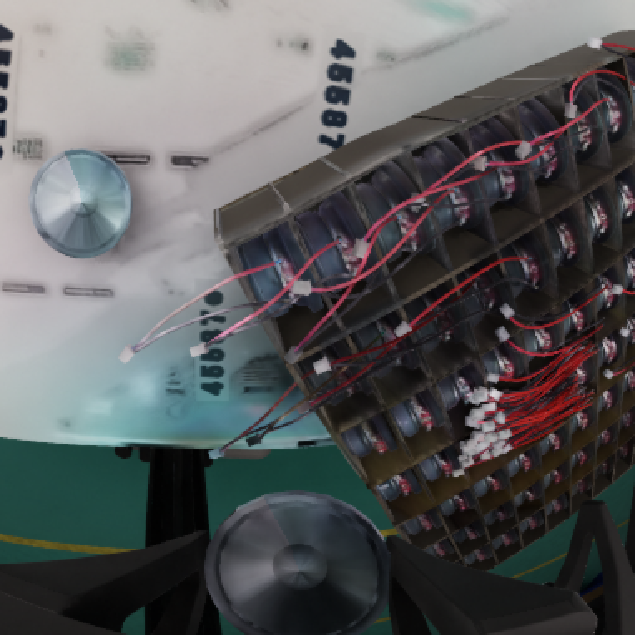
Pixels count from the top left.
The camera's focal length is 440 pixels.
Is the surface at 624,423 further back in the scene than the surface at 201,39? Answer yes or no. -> Yes.
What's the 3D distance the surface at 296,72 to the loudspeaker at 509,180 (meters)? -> Approx. 0.125 m.
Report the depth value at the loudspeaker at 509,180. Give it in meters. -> Approx. 0.203 m.
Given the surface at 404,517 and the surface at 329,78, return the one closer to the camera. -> The surface at 329,78.
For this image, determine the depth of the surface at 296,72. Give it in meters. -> Approx. 0.205 m.
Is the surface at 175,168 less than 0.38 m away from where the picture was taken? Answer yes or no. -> Yes.
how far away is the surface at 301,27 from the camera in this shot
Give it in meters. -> Approx. 0.194 m.
